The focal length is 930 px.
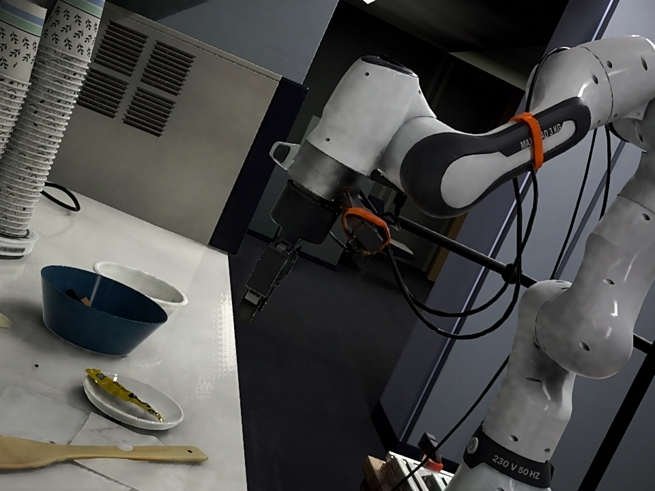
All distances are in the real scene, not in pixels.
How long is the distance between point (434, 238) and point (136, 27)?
848 mm

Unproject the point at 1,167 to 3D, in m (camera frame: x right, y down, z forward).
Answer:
(-0.499, -0.120, 1.446)

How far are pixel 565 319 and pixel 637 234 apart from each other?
0.159 m

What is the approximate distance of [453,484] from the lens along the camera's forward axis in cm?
136.4

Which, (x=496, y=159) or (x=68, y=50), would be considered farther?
(x=68, y=50)

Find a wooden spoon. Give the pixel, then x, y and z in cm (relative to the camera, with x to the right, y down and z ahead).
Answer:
[35,454], at (-26.6, 19.1, 86.2)

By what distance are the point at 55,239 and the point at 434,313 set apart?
2.847ft

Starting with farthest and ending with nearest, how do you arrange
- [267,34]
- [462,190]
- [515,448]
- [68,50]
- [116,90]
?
[267,34] → [116,90] → [68,50] → [515,448] → [462,190]

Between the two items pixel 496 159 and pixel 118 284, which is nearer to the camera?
pixel 496 159

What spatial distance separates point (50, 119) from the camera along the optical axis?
1.447m

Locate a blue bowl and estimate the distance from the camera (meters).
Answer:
(121, 331), 1.197 meters

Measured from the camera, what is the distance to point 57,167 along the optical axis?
2.185 m

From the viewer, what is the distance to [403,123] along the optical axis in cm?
112.0

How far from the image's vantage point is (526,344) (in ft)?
4.467

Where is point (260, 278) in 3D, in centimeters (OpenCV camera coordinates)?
(-7.7, 3.8, 108.4)

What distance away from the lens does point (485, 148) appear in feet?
3.471

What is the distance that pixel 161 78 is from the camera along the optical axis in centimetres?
217.3

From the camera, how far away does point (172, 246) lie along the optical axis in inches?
82.24

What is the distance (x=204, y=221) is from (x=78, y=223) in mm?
405

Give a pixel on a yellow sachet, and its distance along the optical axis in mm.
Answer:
[99,376], 1078 mm
